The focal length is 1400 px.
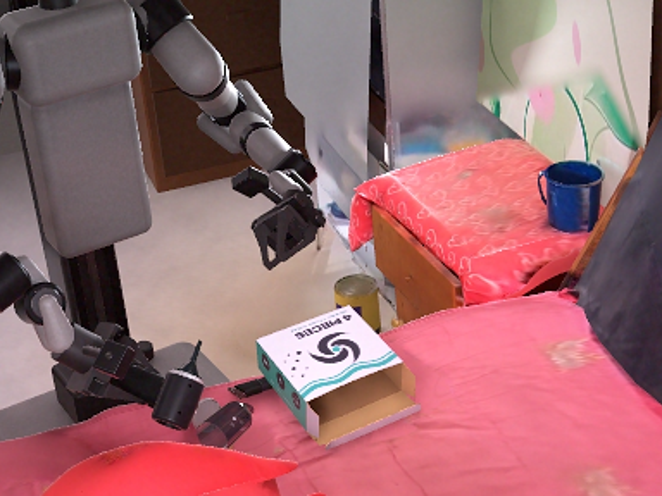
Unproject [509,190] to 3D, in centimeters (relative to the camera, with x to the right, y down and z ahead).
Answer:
(30.5, -9.9, 240.8)

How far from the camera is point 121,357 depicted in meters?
1.800

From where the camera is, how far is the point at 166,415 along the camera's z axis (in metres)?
1.870

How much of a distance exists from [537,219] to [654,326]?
33.7 cm

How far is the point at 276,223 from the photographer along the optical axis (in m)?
2.096

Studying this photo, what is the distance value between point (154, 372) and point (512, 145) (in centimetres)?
91.7

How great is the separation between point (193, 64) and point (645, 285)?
76.6 centimetres

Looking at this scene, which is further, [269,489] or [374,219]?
[374,219]

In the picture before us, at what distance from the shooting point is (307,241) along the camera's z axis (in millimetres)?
2082

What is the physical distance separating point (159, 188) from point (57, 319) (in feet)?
6.618

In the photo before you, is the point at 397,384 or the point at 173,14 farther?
the point at 173,14

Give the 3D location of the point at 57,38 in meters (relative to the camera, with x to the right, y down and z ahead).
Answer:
(-0.407, -0.312, 2.082)

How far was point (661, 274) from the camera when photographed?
6.757 ft

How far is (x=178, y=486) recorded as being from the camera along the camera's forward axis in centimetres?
158.5

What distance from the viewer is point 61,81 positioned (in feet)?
6.929

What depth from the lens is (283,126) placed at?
3.853m

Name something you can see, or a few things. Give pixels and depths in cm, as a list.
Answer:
- clear grey dust cup [238, 415]: 197.6 cm
- blue container [581, 183]: 230.0 cm
- red patterned cloth [474, 214]: 234.4 cm

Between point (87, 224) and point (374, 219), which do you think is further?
point (374, 219)
